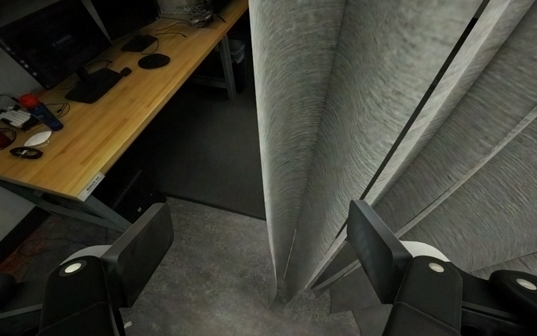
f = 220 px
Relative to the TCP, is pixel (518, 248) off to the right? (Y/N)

Y.

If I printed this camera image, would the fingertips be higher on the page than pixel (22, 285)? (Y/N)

Y.

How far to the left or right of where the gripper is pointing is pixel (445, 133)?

Right by 22.8 cm.

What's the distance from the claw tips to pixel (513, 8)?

25.6 cm.

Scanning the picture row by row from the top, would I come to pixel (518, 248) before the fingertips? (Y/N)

N.

